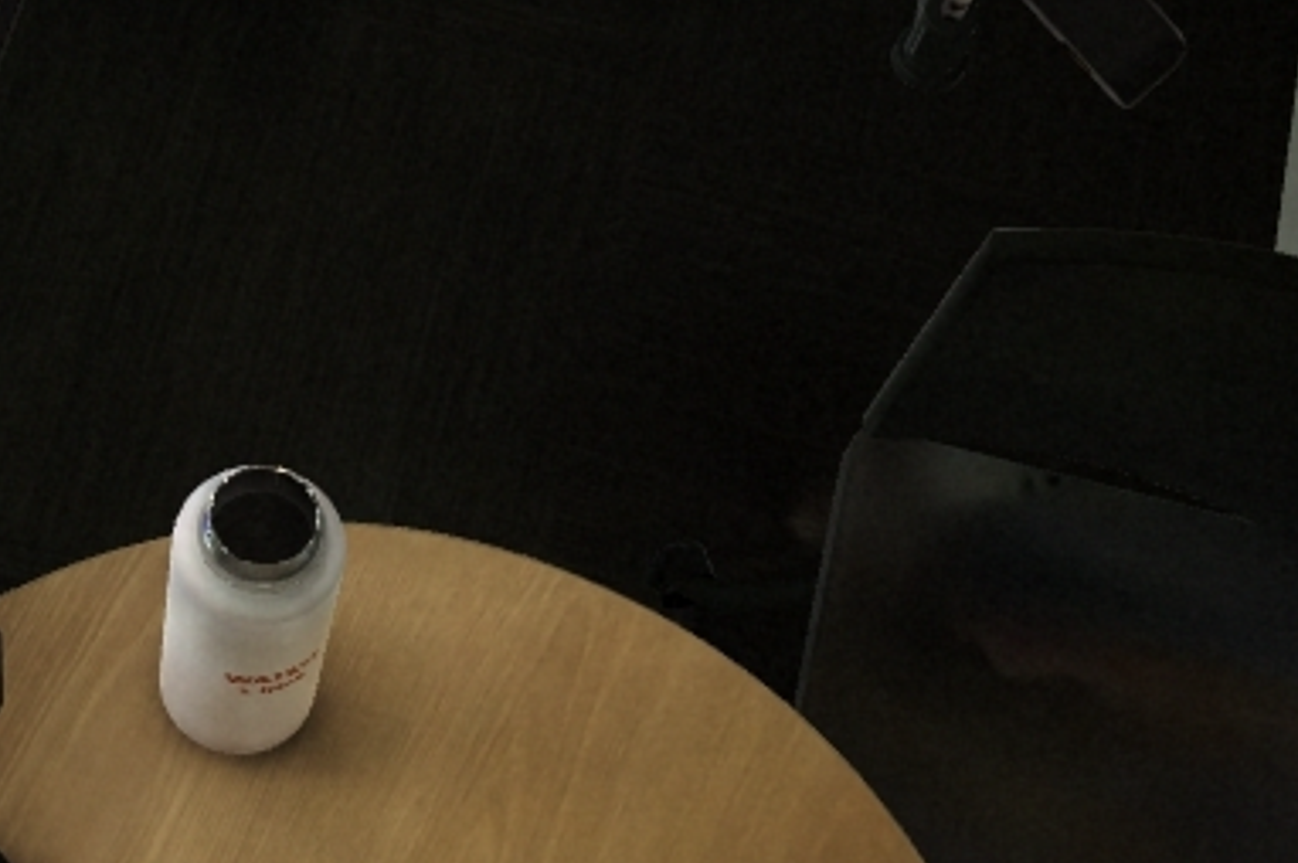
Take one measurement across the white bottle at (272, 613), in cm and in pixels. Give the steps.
Actual size ≈ 8.9 cm
Edge pixels: (167, 596), (332, 623)
Size in pixels = √((332 − 167)² + (623 − 596)²) = 167 px
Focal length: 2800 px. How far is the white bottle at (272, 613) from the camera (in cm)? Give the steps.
Distance = focal length × actual size / size in pixels = 2800 × 8.9 / 167 = 149.2 cm
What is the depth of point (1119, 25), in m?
1.033
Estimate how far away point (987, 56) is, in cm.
267.1
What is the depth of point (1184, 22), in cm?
270.2
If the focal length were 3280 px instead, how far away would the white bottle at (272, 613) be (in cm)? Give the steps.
Distance = focal length × actual size / size in pixels = 3280 × 8.9 / 167 = 174.8 cm
